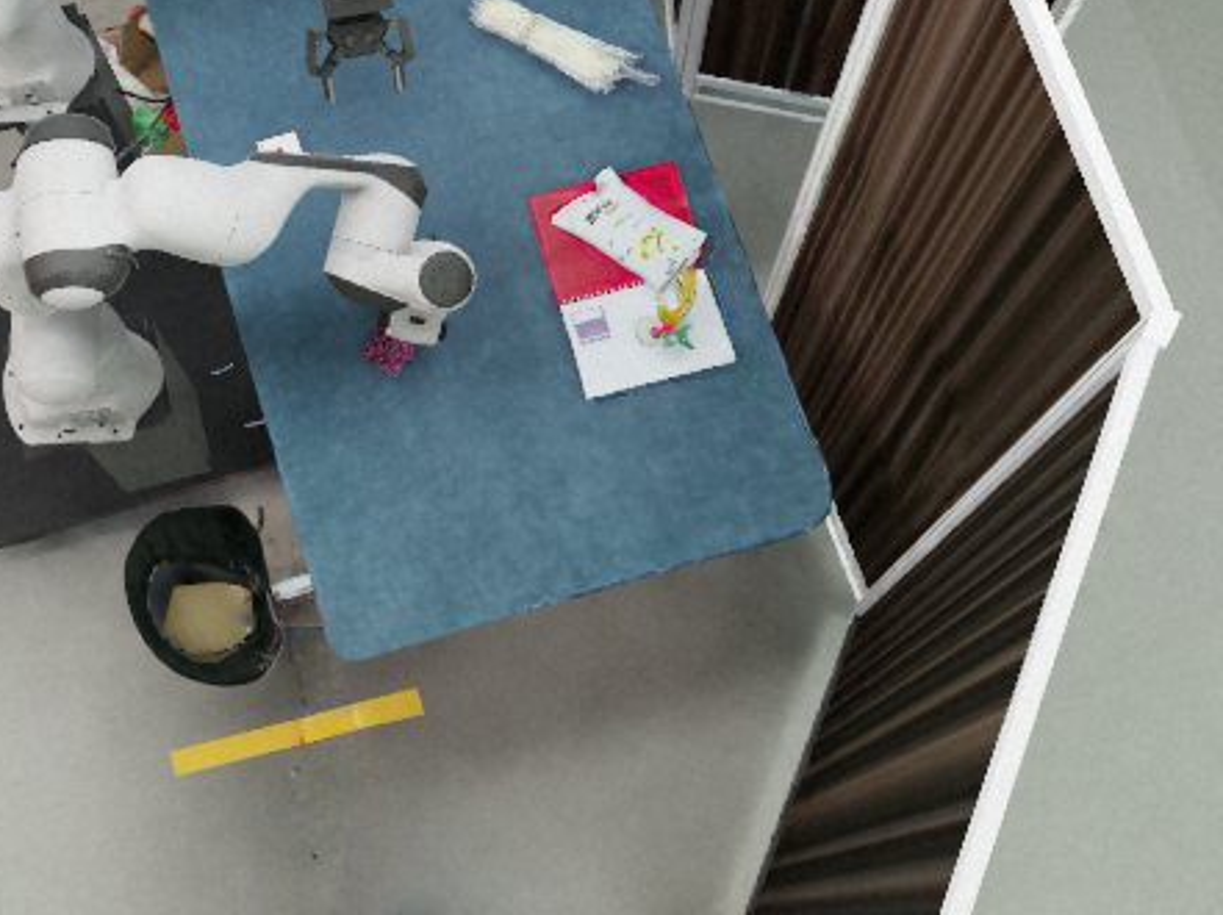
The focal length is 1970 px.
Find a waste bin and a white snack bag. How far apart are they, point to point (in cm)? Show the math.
Waste bin: pixel (176, 572), depth ~ 325.1 cm
White snack bag: pixel (622, 228), depth ~ 280.9 cm
Offset across the image ~ 89.1 cm
Depth offset = 325.1 - 280.9 = 44.2 cm
Total distance = sqrt(offset across the image**2 + depth offset**2) = sqrt(89.1**2 + 44.2**2) = 99.5 cm
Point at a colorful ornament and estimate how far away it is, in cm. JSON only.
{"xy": [653, 328], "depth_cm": 277.7}
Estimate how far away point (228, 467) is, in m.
3.331
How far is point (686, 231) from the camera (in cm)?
282.1
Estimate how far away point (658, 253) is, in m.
2.806
